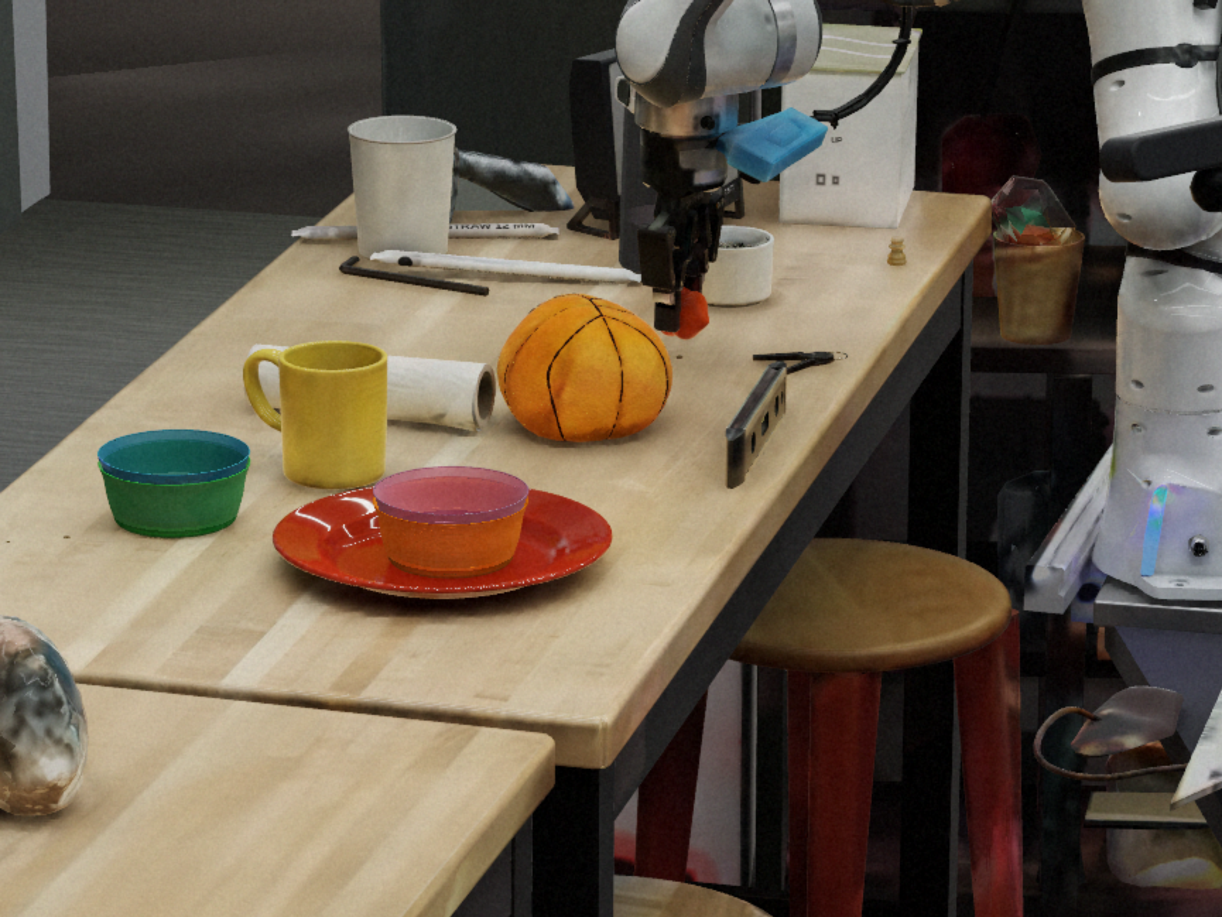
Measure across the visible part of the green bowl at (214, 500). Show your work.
True span ~ 10.4 cm
Opposite edges: (109, 501), (242, 496)
Span in the image = sqrt((242 - 109)**2 + (501 - 496)**2) = 133 px
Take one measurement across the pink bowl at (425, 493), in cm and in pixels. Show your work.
True span ~ 11.6 cm
Opposite edges: (374, 495), (526, 495)
Span in the image = 526 - 374 = 152 px
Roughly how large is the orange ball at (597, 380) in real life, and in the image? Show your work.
True span ~ 13.8 cm
Opposite edges: (512, 332), (658, 415)
Span in the image = sqrt((658 - 512)**2 + (415 - 332)**2) = 168 px
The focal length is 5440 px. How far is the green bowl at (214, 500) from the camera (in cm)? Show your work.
Distance = focal length * true span / span in the image = 5440 * 10.4 / 133 = 425.4 cm
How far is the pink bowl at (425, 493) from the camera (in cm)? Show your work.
Distance = focal length * true span / span in the image = 5440 * 11.6 / 152 = 415.2 cm
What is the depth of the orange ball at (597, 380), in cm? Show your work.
Distance = focal length * true span / span in the image = 5440 * 13.8 / 168 = 446.9 cm
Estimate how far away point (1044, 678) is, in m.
5.82
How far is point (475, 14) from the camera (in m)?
5.54
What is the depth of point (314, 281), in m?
4.92
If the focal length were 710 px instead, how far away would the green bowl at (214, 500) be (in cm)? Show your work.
Distance = focal length * true span / span in the image = 710 * 10.4 / 133 = 55.5 cm
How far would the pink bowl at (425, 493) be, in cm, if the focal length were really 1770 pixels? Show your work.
Distance = focal length * true span / span in the image = 1770 * 11.6 / 152 = 135.1 cm
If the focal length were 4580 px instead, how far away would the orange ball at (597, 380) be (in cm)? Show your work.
Distance = focal length * true span / span in the image = 4580 * 13.8 / 168 = 376.2 cm
